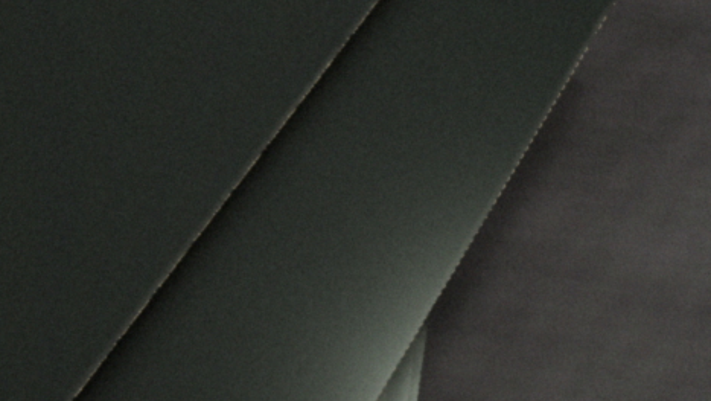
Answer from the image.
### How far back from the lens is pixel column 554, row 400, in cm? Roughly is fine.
27 cm or so.

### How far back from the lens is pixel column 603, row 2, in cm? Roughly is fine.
19 cm or so.

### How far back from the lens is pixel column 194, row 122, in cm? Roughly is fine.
18 cm or so.

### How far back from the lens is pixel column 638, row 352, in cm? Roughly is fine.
28 cm or so.

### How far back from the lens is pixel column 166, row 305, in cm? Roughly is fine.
17 cm or so.

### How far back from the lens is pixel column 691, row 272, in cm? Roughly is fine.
29 cm or so.

